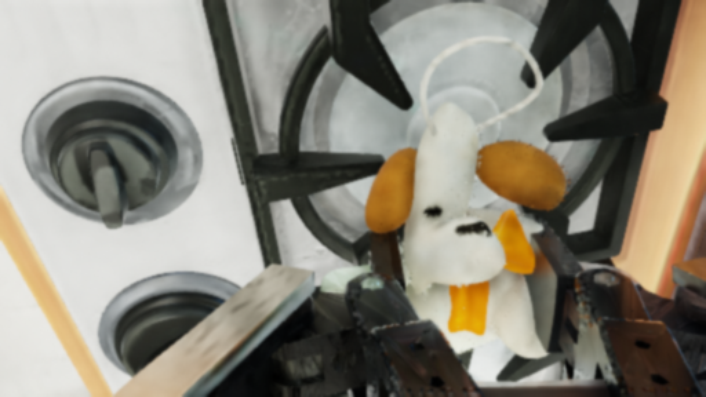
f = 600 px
Q1. Which of these two is further from the camera: the stove knob @ (135, 146), the surface at (166, 297)?
A1. The surface at (166, 297)

Q2. From where this photo was taken, how far away is the surface at (480, 312)?
A2. 15.6 cm

Q3. Tell me the distance from the camera to the surface at (80, 163).
A3. 16.4 cm

Q4. Order the surface at (7, 265) and the surface at (574, 95) by distance to the camera: which is closest?
A4. The surface at (574, 95)

Q5. How much distance separates the camera from the surface at (651, 170)?
A5. 25.1 cm

Q6. Does the surface at (655, 175) sit beyond the 42 cm mark from the camera? Write 1 for yes and 0 for no.
A6. 0

